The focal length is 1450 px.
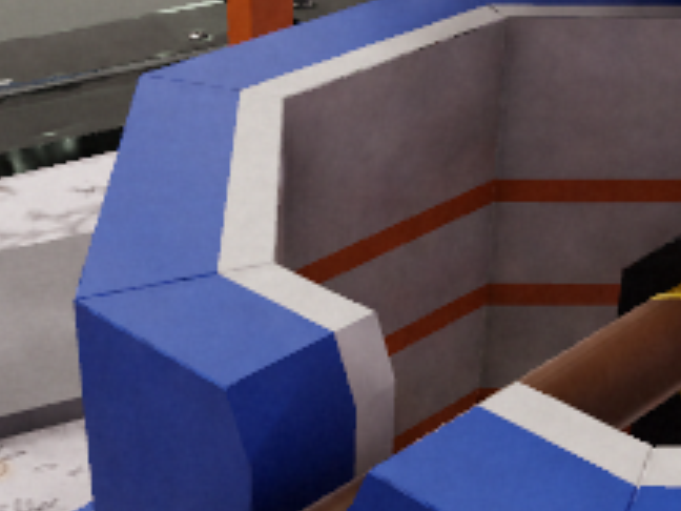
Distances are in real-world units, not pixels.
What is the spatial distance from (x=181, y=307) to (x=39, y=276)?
1.036 ft

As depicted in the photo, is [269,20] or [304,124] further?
[269,20]

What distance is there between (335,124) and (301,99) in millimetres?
10

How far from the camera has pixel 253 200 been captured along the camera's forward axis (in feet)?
0.654

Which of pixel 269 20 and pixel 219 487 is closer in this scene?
pixel 219 487

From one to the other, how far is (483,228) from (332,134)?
0.054 meters

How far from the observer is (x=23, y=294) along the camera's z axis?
0.467 m

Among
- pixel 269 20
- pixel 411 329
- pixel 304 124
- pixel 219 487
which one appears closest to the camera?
pixel 219 487

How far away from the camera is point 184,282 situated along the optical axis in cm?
17.8

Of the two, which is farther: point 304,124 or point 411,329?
point 411,329

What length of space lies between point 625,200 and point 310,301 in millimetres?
128

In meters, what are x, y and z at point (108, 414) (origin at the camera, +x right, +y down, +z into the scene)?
(-0.029, 0.020, 0.177)

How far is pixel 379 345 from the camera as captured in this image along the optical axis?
6.80 inches

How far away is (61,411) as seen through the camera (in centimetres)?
41.3

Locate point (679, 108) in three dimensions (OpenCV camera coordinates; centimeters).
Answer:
(6.4, -2.7, 27.8)

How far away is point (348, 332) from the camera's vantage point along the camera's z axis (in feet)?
0.556

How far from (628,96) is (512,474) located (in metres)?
0.147

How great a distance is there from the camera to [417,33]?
0.856ft

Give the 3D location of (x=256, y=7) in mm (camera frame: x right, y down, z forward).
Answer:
(-25, -73, 434)

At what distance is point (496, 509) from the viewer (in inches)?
5.45

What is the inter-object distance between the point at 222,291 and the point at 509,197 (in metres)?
0.120

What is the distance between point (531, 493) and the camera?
14.1 cm

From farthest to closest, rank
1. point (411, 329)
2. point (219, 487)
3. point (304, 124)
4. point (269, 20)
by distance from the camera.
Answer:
point (269, 20) > point (411, 329) > point (304, 124) > point (219, 487)
